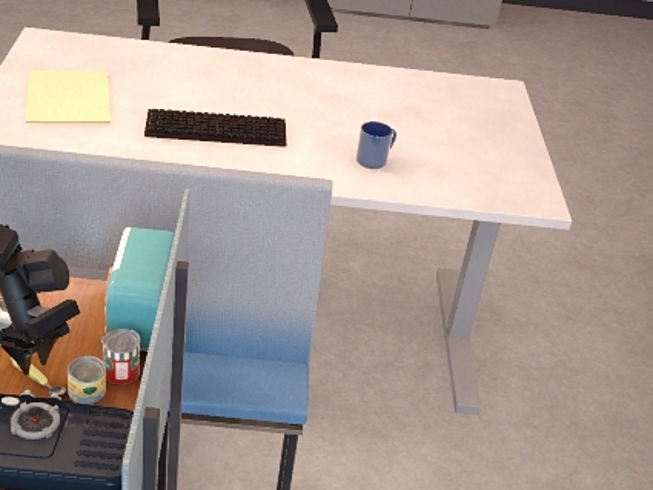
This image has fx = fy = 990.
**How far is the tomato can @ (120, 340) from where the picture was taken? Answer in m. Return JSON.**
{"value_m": 1.78}

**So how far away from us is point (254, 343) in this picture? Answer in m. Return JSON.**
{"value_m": 2.18}

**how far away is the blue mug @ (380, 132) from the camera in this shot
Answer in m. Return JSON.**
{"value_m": 2.49}

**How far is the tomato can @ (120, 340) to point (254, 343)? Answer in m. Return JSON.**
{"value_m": 0.45}

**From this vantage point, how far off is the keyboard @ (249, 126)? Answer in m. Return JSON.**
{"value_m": 2.53}

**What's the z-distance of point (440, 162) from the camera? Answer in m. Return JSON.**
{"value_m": 2.54}

